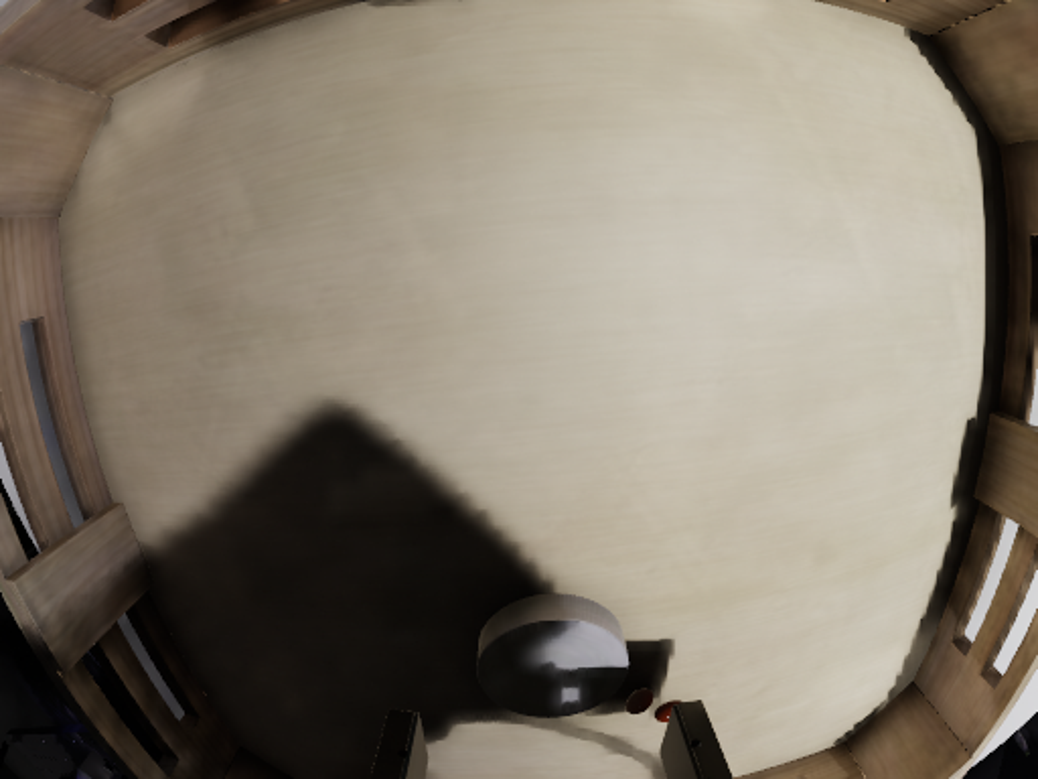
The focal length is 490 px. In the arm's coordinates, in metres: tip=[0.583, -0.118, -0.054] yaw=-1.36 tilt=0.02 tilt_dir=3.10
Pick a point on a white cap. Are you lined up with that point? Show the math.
White cap: at (546, 654)
Where the gripper would land: (545, 690)
Gap right in the image: about 0.000 m
Gap up in the image: about 0.014 m
Image right, in the arm's axes = (cos(yaw), sin(yaw)) = (cos(-1.36), sin(-1.36)) = (0.209, -0.978)
Image up, in the arm's axes = (-sin(yaw), cos(yaw)) = (0.978, 0.209)
Move = gap right * image right + gap up * image up = 0.000 * (0.209, -0.978) + 0.014 * (0.978, 0.209) = (0.014, 0.003) m
Goal = tip + move = (0.583, -0.118) + (0.014, 0.003) = (0.597, -0.115) m
Length of the move = sqrt(0.014^2 + 0.003^2) = 0.014 m
Lined up (within 0.02 m)? 0.014 < 0.02, so yes
